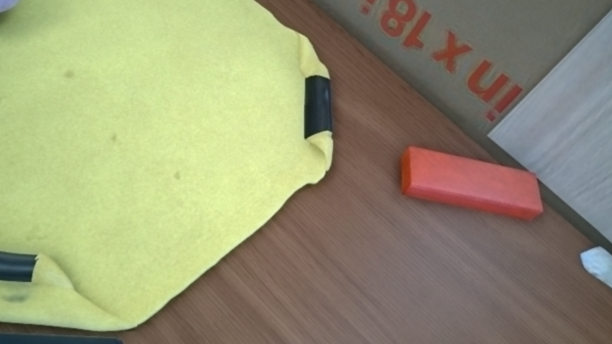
Q1. How much distance lies between the red block at [439, 173] and the point at [431, 191], point to point? (Unit: inches)
A1. About 0.5 in apart.

Q2. Guess how far the red block at [439, 173] is from the lens. (Unit: inches)
A2. Roughly 10.8 in from the viewpoint.

Q3. The point at [431, 191] is how far from the camera? (Unit: inches)
A3. About 10.7 in from the camera.

Q4. What depth does the camera see the point at [510, 229] at? (Unit: inches)
A4. The camera is 11.1 in from the point at [510, 229].

